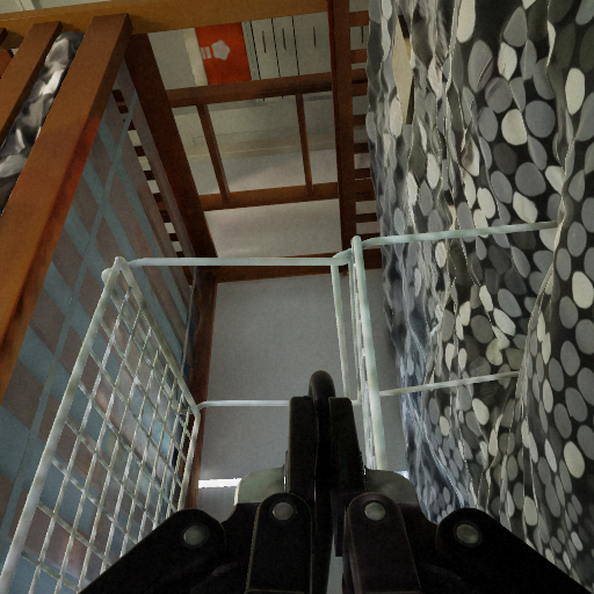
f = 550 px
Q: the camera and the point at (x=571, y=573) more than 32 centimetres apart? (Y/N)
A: Y
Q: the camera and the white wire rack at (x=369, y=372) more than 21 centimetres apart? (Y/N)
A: Y
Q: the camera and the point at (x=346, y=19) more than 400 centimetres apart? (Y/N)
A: N
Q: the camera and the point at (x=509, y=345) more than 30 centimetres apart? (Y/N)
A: Y
